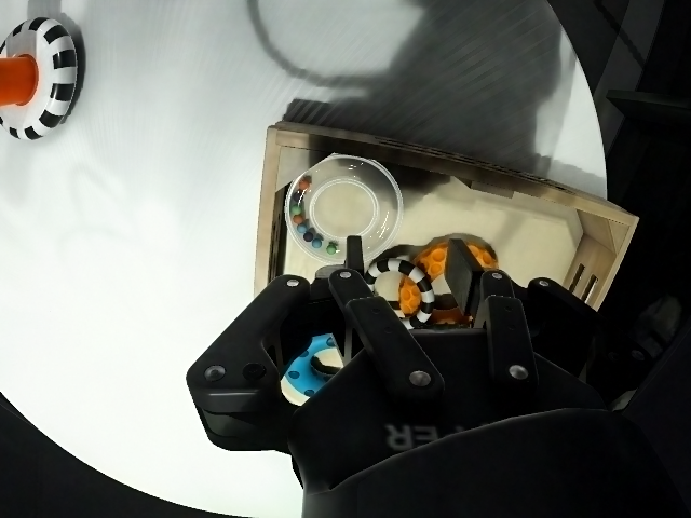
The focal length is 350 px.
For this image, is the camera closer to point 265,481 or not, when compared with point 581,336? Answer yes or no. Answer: no
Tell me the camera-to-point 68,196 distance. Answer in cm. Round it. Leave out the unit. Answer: 24
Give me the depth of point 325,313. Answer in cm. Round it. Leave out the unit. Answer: 12
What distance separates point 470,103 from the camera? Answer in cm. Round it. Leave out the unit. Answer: 23
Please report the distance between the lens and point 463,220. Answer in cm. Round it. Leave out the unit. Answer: 26
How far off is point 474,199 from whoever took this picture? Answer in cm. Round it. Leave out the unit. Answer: 26
